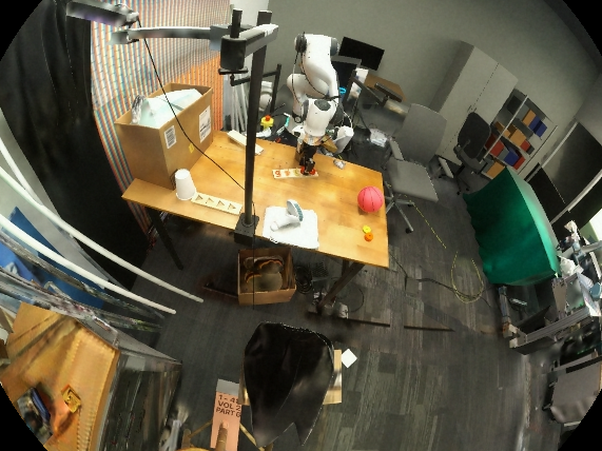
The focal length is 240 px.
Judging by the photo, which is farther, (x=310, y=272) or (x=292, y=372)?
(x=310, y=272)

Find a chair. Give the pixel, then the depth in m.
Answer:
(411,178), 1.894 m

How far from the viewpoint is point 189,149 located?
2.983 feet

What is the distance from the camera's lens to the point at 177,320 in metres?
1.347

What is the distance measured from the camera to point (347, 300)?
5.534 ft

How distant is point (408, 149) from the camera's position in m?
1.973

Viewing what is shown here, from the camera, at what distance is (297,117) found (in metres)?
1.373

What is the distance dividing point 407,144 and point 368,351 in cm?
177.3

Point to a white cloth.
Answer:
(306, 235)

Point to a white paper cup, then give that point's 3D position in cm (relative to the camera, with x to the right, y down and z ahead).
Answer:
[189, 189], at (-45.0, -14.5, 87.1)

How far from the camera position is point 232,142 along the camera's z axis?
3.800 ft

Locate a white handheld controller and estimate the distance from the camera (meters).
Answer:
(286, 220), 0.889 meters

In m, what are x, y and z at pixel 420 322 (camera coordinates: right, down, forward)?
(0.984, 0.811, 1.670)

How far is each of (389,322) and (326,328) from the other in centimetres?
51.9

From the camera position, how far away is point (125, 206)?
116.7 centimetres

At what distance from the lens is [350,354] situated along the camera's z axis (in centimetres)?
144.8

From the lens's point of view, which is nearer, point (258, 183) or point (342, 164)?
point (258, 183)

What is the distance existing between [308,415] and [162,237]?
1.141 m

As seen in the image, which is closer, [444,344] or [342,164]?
[342,164]

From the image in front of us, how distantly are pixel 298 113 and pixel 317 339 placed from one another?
1.255 metres

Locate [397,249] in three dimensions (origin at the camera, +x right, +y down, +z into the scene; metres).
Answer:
(0.903, 0.223, 2.066)
